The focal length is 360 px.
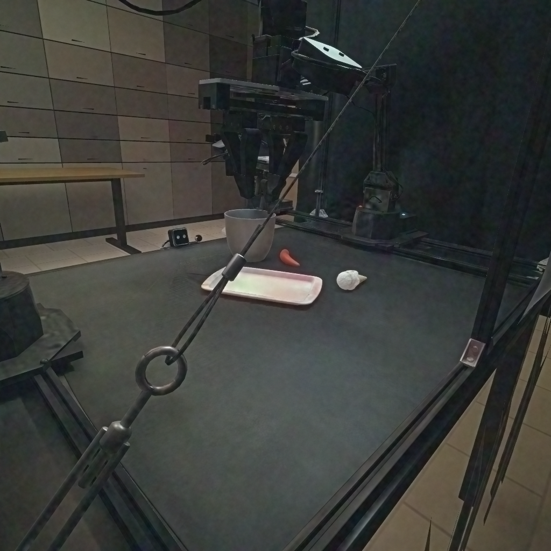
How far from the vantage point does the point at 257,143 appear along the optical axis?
38.2 centimetres

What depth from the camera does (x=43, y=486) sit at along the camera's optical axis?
30.2 centimetres

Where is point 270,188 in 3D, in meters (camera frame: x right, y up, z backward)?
(-0.006, 0.107, -0.445)

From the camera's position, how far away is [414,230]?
1.161 m

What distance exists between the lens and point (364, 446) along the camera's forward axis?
35.4 cm

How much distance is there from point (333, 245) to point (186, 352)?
2.172 ft

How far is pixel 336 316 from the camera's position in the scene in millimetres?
622

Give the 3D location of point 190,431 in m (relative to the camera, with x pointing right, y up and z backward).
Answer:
(-0.085, -0.156, -0.364)

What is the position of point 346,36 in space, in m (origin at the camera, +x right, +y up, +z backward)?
(0.228, 0.772, -1.171)

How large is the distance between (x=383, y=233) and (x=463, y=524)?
0.678 metres

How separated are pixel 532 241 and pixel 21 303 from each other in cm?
109.0

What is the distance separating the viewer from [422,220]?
1.155 metres

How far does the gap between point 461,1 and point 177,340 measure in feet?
3.905

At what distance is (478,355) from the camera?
46.1cm

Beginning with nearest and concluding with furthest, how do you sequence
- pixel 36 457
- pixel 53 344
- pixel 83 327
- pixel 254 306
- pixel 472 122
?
1. pixel 36 457
2. pixel 53 344
3. pixel 83 327
4. pixel 254 306
5. pixel 472 122

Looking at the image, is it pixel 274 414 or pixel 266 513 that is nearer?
pixel 266 513

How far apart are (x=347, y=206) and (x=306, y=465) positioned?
3.540ft

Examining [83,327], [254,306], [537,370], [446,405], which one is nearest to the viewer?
[446,405]

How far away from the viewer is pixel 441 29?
38.46 inches

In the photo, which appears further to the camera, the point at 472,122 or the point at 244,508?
the point at 472,122

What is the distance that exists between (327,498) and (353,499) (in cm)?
2.9

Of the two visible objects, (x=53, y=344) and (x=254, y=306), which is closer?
(x=53, y=344)

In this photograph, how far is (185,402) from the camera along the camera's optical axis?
403 mm
